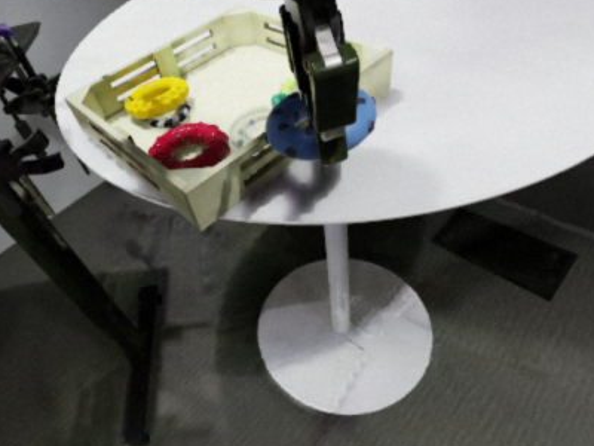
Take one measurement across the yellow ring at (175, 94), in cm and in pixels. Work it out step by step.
Physical size ≈ 8.7 cm
Opposite edges: (126, 110), (188, 85)
Size in pixels = √((188 − 126)² + (110 − 85)²) = 67 px
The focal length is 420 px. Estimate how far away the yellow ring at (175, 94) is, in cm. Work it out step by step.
Depth = focal length × physical size ÷ size in pixels = 420 × 8.7 ÷ 67 = 54.5 cm
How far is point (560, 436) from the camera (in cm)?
115.2
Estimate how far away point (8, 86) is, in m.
0.808
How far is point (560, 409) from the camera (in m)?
1.194
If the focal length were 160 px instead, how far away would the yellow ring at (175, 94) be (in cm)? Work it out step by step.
Depth = focal length × physical size ÷ size in pixels = 160 × 8.7 ÷ 67 = 20.8 cm
